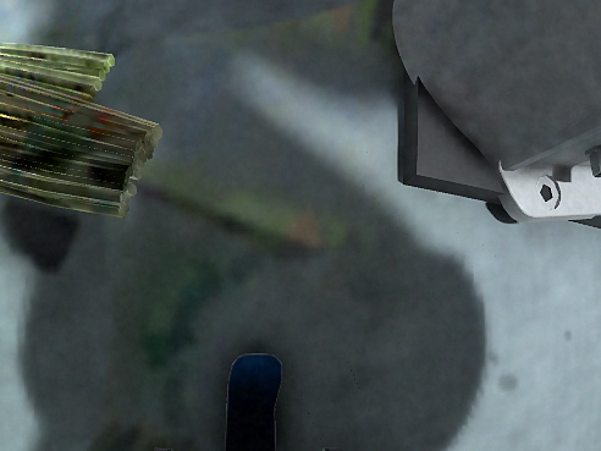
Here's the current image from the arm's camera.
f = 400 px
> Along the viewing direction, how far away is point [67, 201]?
In camera coordinates, point [67, 201] has a depth of 14.8 cm.
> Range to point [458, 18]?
The range from the camera to point [458, 18] is 14.1 cm.
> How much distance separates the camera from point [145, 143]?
The camera is separated from point [145, 143] by 15.4 cm.
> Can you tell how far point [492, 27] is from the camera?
The image puts point [492, 27] at a depth of 12.8 cm.
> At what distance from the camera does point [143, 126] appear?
In camera coordinates, point [143, 126] has a depth of 15.5 cm.
